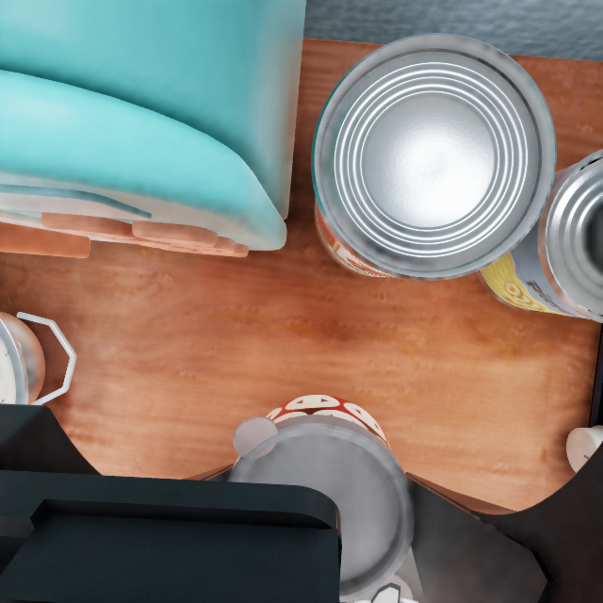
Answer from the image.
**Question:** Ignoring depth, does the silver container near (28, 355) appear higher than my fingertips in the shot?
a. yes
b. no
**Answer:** a. yes

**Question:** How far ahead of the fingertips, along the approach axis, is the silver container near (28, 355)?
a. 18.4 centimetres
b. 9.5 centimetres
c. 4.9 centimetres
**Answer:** c. 4.9 centimetres

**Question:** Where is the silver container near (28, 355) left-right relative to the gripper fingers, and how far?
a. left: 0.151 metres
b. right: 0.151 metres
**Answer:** a. left: 0.151 metres

